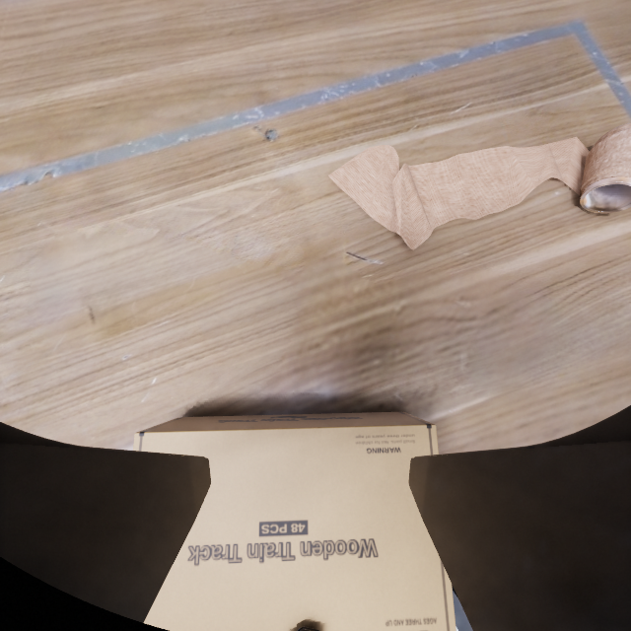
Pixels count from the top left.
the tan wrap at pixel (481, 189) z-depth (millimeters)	301
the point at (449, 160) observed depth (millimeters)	307
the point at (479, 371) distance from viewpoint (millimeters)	264
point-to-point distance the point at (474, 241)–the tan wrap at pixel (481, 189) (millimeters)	60
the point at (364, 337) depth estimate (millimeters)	267
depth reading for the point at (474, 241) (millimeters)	291
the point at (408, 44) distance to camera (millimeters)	340
